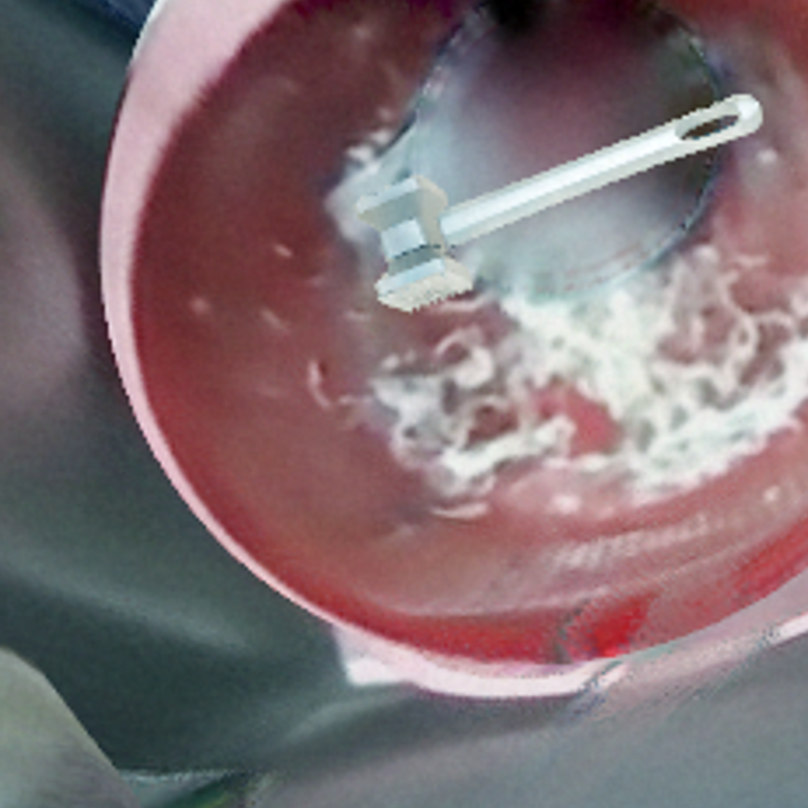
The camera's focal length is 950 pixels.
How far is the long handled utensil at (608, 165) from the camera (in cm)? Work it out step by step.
Physical span ≈ 21.9 cm
Edge pixels: (384, 255), (758, 106)
Span in the image = √((758 − 384)² + (255 − 106)²) = 403 px
Depth = focal length × physical span ÷ span in the image = 950 × 21.9 ÷ 403 = 51.6 cm
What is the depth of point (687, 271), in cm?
50.0
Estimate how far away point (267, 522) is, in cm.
43.9
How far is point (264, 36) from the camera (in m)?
0.52
